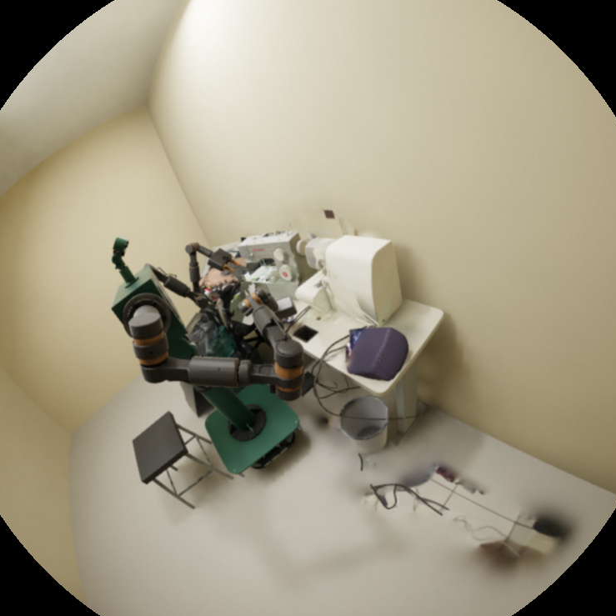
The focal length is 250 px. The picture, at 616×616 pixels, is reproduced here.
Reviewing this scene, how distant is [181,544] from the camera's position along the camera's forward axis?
2.993ft

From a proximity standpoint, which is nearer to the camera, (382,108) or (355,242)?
(382,108)

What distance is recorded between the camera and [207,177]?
168.2 cm

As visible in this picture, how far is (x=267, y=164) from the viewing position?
1098 mm

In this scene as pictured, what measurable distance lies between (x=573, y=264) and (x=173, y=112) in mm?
2508

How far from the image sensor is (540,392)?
63.5cm

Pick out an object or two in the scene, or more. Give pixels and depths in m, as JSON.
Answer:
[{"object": "purple bag", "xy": [369, 349], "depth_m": 0.760}, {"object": "pinkish-brown garment", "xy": [213, 277], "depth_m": 1.643}, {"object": "white overlock machine", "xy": [367, 276], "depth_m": 0.781}]

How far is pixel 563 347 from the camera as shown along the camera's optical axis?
501 millimetres

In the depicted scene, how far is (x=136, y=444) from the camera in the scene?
1.10 m

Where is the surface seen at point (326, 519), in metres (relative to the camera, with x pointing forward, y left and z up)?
(0.955, -0.095, -1.063)

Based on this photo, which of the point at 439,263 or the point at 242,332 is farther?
the point at 242,332

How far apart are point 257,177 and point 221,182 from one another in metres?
0.50

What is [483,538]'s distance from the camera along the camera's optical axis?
1.956 ft

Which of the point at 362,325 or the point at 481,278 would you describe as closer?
the point at 481,278

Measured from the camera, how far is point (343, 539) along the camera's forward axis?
84.3 cm

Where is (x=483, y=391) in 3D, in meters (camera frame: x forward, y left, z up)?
(0.897, -0.783, -0.368)

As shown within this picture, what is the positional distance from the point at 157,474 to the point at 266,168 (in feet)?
5.50

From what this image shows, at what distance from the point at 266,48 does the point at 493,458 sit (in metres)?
2.12
